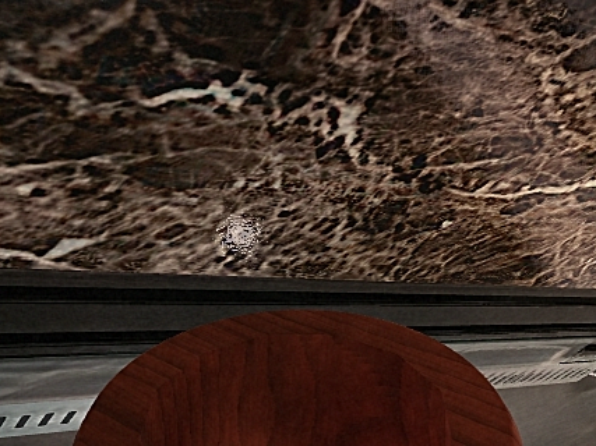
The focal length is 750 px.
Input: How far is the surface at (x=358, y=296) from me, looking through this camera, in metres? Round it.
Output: 0.34 m
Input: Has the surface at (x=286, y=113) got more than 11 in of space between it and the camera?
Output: No
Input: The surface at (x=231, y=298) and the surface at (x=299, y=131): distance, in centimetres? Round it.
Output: 10 cm
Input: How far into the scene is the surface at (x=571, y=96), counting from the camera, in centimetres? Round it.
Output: 25 cm
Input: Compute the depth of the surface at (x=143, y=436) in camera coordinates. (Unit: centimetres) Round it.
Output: 10 cm
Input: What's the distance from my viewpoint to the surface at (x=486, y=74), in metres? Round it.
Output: 0.22 m
